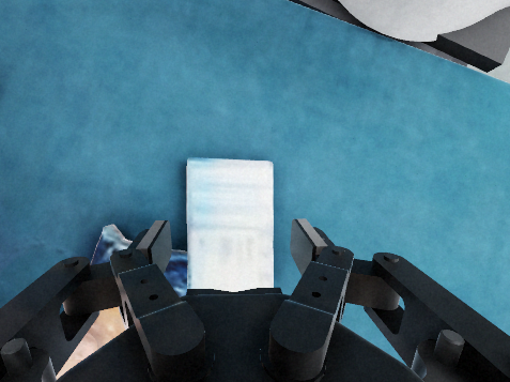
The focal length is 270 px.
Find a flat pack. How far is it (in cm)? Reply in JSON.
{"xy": [241, 191], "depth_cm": 16.8}
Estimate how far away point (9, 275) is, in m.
0.182
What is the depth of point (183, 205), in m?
0.184
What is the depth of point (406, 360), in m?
0.086
